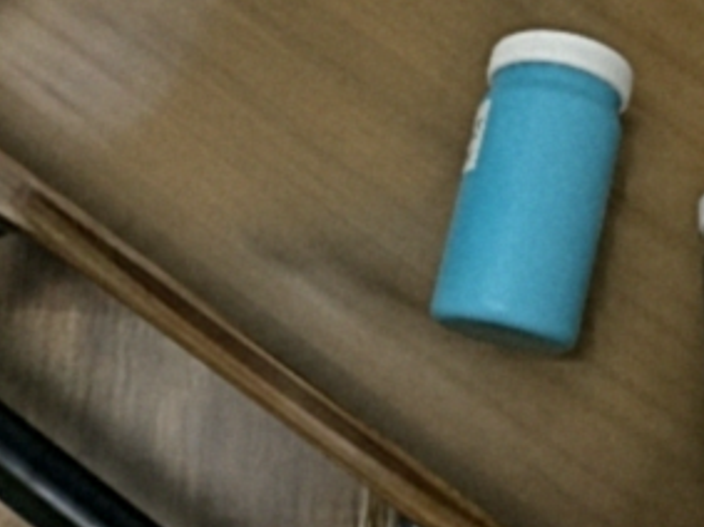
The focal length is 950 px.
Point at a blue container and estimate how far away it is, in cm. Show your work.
Location: (533, 289)
Edge pixels: (498, 345), (560, 67)
Span in the image = √((560 − 498)² + (345 − 67)²) = 285 px
Physical span ≈ 7.9 cm
Depth = focal length × physical span ÷ span in the image = 950 × 7.9 ÷ 285 = 26.3 cm
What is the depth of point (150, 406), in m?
0.32
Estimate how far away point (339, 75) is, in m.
0.30
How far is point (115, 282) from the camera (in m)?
0.22
